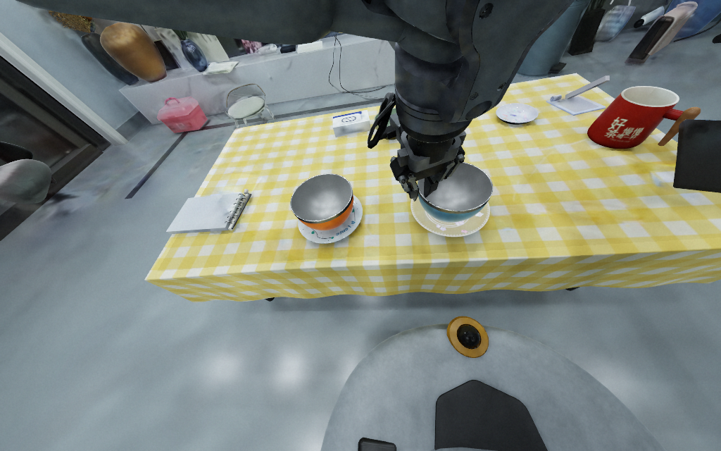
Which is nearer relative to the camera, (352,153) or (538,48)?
(352,153)

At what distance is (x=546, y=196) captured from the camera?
40.5 cm

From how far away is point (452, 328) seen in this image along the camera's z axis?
40.5cm

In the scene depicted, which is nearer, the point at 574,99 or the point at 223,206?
the point at 223,206

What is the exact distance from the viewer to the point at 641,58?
1.217 metres

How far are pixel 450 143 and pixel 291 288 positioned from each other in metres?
0.428

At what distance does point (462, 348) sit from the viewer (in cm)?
38.3

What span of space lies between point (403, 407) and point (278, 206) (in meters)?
0.467

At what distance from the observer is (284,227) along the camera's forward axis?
18.31 inches

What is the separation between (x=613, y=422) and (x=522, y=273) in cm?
22.9

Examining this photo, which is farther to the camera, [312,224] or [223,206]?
[223,206]

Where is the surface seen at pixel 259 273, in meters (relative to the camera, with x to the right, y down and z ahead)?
(-0.201, 0.095, 0.418)

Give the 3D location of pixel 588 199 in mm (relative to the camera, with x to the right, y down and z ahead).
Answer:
(419, -47, 387)

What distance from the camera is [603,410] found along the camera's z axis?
1.045ft

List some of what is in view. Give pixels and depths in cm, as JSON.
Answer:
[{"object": "red mug", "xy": [631, 107], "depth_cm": 39.0}, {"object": "orange steel bowl", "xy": [316, 194], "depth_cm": 45.8}, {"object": "small white box", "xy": [361, 120], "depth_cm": 60.8}, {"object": "pink case", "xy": [186, 111], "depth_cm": 156.2}, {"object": "beige black slab", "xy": [652, 43], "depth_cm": 116.1}, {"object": "white ring binder", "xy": [225, 211], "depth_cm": 50.2}]

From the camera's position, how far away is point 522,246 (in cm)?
35.7

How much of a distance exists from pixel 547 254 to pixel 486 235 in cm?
9.1

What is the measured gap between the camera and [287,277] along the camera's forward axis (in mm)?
432
